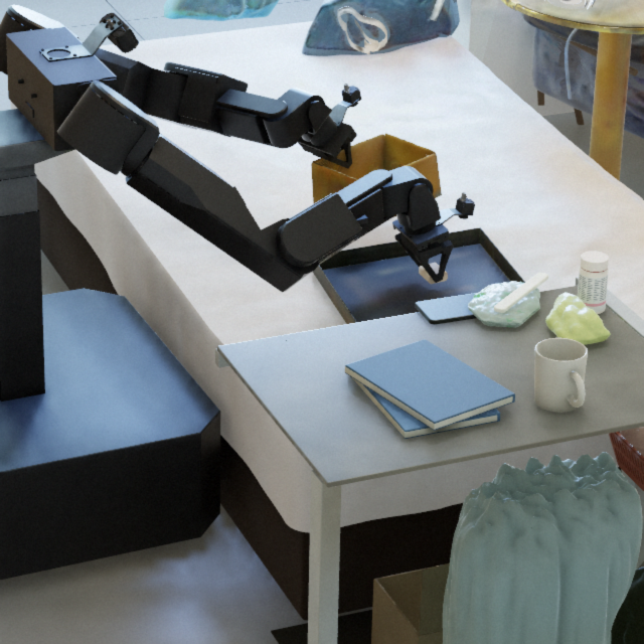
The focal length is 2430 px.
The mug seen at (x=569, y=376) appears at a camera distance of 3.47 m.
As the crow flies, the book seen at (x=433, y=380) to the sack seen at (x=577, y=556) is 0.34 m.
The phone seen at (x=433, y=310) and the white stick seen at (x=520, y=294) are 0.14 m apart.
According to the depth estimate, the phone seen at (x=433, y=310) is 3.77 m from the camera.
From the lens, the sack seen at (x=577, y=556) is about 3.56 m away.
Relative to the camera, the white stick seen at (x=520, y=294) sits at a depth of 3.79 m.
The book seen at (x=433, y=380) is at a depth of 3.52 m.
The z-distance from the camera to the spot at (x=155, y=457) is 4.12 m.
